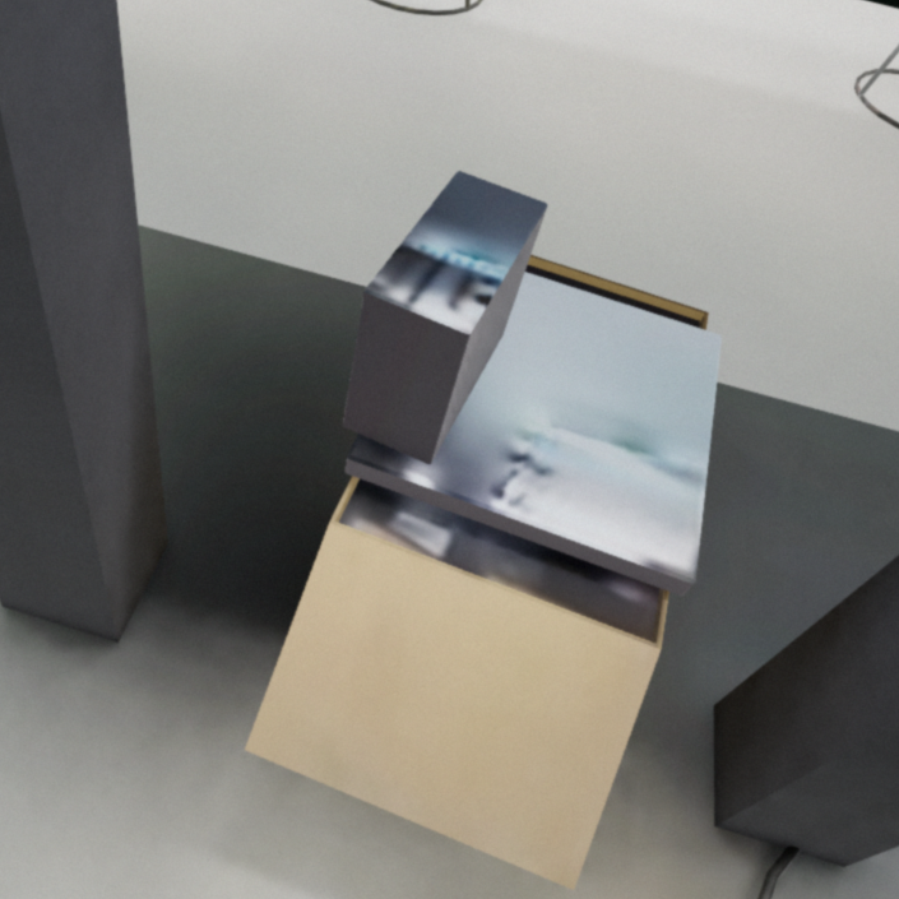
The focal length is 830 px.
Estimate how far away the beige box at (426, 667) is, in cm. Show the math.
Physical size ~ 29.9 cm
Edges: (293, 618), (627, 742)
Size in pixels = sqrt((627 - 293)**2 + (742 - 618)**2) = 356 px
Depth = focal length * physical size / size in pixels = 830 * 29.9 / 356 = 69.7 cm
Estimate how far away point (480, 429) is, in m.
0.784
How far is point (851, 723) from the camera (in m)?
0.704
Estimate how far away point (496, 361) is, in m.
0.846
